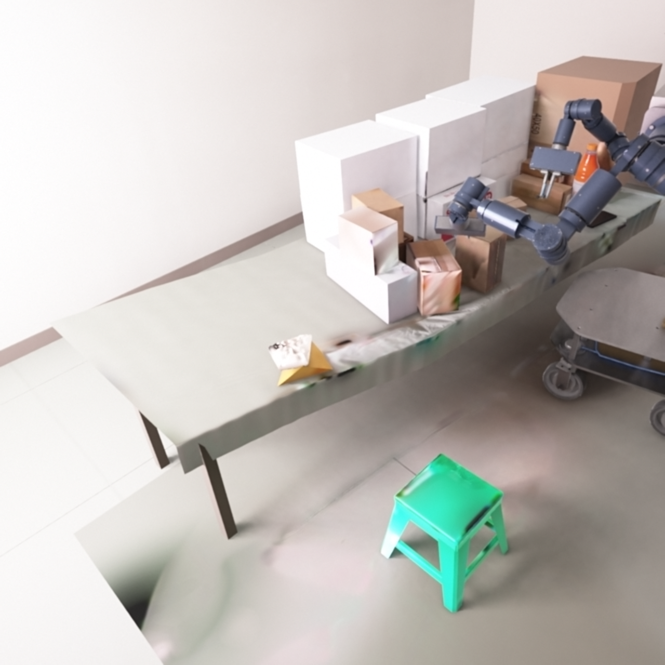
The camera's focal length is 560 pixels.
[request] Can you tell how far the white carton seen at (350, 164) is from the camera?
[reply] approximately 2.1m
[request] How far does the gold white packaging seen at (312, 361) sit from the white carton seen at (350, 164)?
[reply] approximately 0.8m
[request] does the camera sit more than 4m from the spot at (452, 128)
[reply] no
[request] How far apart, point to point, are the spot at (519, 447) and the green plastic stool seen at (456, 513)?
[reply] approximately 0.6m
